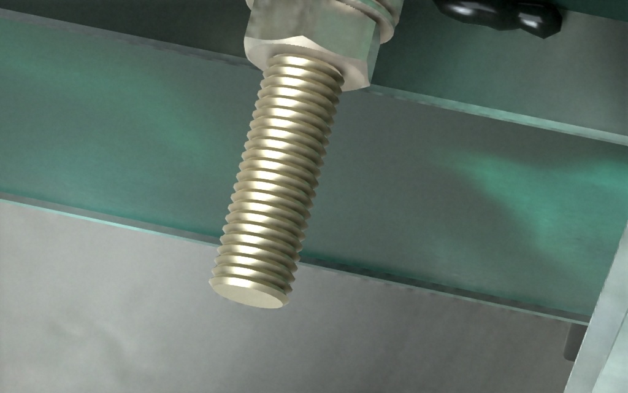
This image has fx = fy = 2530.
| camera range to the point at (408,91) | 3.1 feet |
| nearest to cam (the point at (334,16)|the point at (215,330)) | the point at (334,16) |
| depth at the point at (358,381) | 4.9 feet |
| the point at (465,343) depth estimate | 4.9 feet |
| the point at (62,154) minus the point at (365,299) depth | -0.7 feet |
